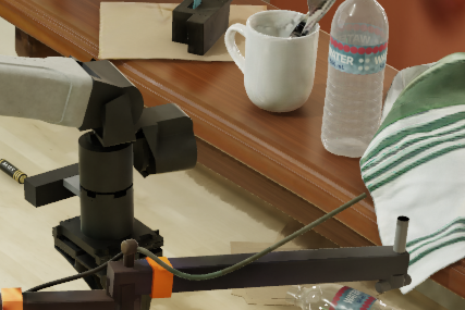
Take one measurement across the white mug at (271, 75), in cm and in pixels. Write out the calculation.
Actual size ≈ 12.0 cm
Edges: (271, 10), (271, 112)
Apparent size = 112 - 10 = 102 px
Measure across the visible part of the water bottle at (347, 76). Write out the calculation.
Actual size ≈ 6.1 cm
Edges: (327, 75), (383, 80)
Apparent size = √((383 - 327)² + (80 - 75)²) = 56 px
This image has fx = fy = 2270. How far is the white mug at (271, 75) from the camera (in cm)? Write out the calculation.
Depth = focal length × actual size / apparent size = 2270 × 12.0 / 102 = 267.1 cm
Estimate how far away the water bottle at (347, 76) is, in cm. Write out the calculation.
Depth = focal length × actual size / apparent size = 2270 × 6.1 / 56 = 247.3 cm
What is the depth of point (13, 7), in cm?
290.2
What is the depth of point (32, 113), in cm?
228.6
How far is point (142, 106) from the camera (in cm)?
232.4
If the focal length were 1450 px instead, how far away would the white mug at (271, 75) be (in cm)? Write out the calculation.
Depth = focal length × actual size / apparent size = 1450 × 12.0 / 102 = 170.6 cm
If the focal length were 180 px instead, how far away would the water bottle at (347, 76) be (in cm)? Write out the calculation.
Depth = focal length × actual size / apparent size = 180 × 6.1 / 56 = 19.6 cm
